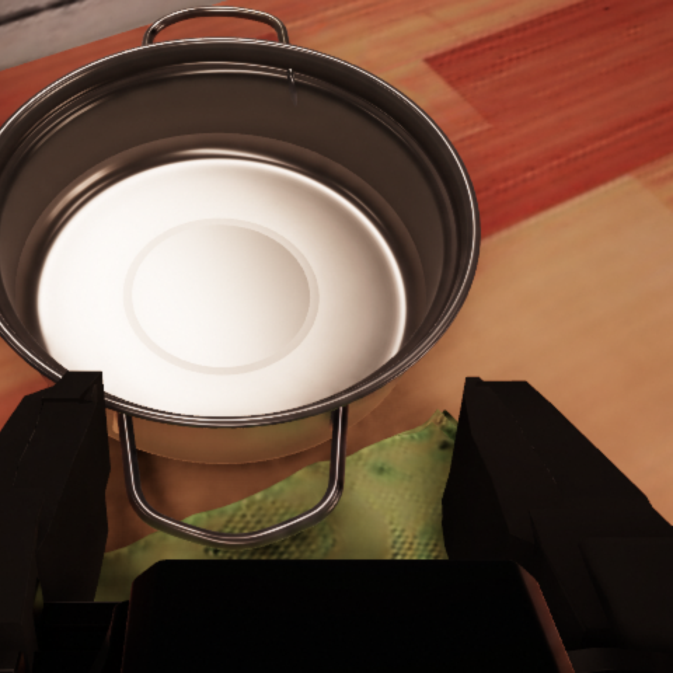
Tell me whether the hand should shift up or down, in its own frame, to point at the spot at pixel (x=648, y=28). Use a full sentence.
For pointing at the spot at pixel (x=648, y=28), the required vertical shift in the end effector's frame is up.
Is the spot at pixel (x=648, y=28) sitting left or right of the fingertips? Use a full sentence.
Aligning the TCP with the spot at pixel (x=648, y=28) requires a shift to the right.
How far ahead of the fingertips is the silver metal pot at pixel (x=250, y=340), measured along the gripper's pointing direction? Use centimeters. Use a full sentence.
To be level with the silver metal pot, the gripper must still advance 5.4 cm.
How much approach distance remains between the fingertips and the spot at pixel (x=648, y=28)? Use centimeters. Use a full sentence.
To be level with the spot at pixel (x=648, y=28), the gripper must still advance 15.5 cm.
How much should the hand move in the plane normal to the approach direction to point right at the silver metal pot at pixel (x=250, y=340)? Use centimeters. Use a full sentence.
In the gripper frame, pointing the fingers straight at the silver metal pot at pixel (x=250, y=340) calls for a shift of 0.2 cm to the left and 1.5 cm down.
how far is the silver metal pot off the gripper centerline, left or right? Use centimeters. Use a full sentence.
To be in line with the silver metal pot, the fingertips should slide 0.2 cm to the left.
